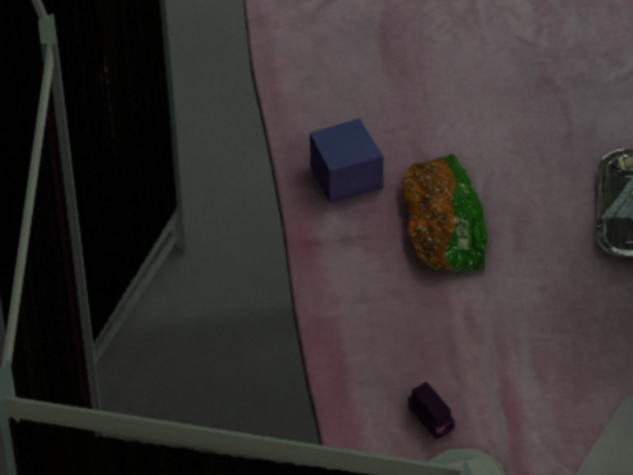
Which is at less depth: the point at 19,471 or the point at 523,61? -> The point at 19,471
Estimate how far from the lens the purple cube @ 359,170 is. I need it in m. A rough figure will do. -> 4.4 m
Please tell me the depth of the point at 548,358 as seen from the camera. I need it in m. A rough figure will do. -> 4.2 m
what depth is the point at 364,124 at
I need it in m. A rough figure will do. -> 4.5 m
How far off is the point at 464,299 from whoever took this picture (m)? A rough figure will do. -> 4.3 m
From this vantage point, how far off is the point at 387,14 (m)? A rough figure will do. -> 4.6 m
